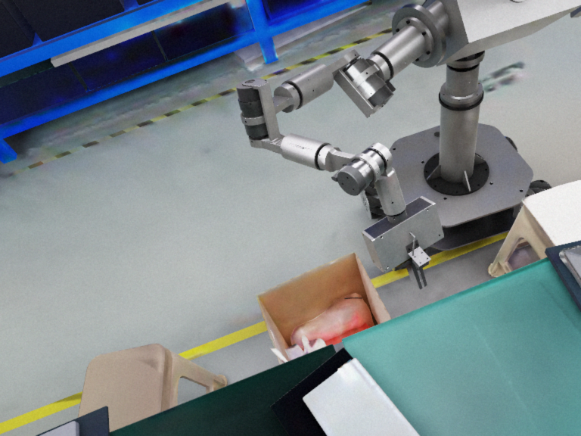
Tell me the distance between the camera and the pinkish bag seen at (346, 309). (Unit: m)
Depth: 1.68 m.
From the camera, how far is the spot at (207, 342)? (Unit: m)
I'd estimate 2.00 m.
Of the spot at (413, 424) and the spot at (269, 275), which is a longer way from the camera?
Farther: the spot at (269, 275)
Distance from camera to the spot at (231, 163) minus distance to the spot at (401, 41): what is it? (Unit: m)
I'd say 1.58 m.
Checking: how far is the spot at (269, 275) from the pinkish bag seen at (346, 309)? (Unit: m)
roughly 0.55 m
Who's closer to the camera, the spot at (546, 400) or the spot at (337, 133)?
Looks like the spot at (546, 400).
